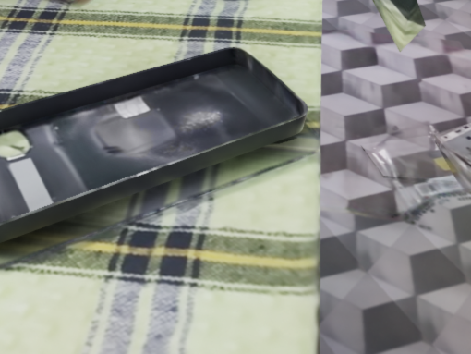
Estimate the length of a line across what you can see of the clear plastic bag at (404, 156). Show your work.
True span ≈ 10.4 cm
Edges: (366, 154), (445, 160)
Span in the image = √((445 - 366)² + (160 - 154)²) = 79 px
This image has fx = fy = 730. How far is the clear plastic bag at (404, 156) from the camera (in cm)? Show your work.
Distance from the camera = focal length · true span / span in the image = 730 · 10.4 / 79 = 96.1 cm
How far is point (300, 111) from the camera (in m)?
0.266
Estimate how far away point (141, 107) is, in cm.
27.8
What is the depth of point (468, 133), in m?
1.019
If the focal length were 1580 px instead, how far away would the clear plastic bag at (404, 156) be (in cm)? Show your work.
Distance from the camera = focal length · true span / span in the image = 1580 · 10.4 / 79 = 208.0 cm
